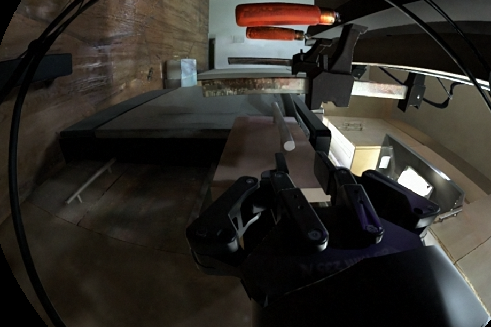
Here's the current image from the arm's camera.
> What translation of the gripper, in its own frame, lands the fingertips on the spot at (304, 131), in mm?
Right by 67mm, down by 54mm, forward by 263mm
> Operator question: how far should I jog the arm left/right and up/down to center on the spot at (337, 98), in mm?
Right by 41mm, up by 53mm
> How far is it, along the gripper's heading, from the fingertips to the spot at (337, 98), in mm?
26mm
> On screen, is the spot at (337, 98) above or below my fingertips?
Above
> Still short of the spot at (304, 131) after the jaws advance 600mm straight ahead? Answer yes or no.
No
